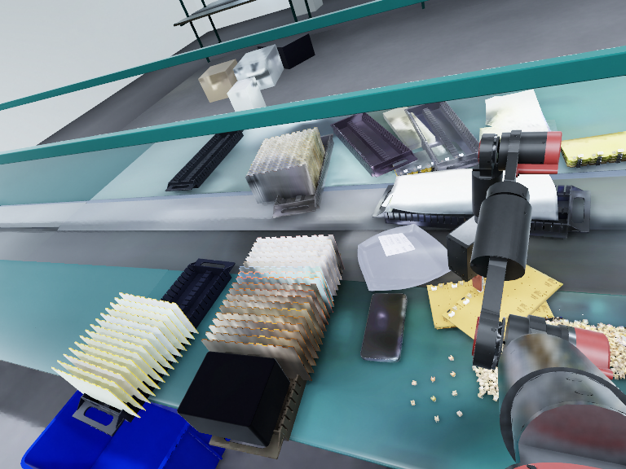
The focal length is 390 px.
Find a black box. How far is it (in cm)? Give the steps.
Location: (248, 401)
Edges: (192, 380), (281, 410)
Span in the image = √((281 − 192)² + (410 − 380)²) = 94 px
True span ≈ 16.7 cm
Depth = focal length × true span ÷ span in the image = 390 × 16.7 ÷ 94 = 69.3 cm
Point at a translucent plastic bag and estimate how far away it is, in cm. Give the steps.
Location: (390, 250)
Edges: (361, 269), (443, 246)
Span in the image = √((443 − 361)² + (269 − 246)²) = 85 px
True span ≈ 19.5 cm
Depth = focal length × true span ÷ span in the image = 390 × 19.5 ÷ 85 = 89.5 cm
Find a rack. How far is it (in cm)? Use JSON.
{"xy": [556, 229], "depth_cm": 81.6}
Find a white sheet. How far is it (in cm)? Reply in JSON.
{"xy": [438, 188], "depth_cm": 101.0}
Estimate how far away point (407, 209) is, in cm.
100.5
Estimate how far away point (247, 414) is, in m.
0.616
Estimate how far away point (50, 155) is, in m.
0.902
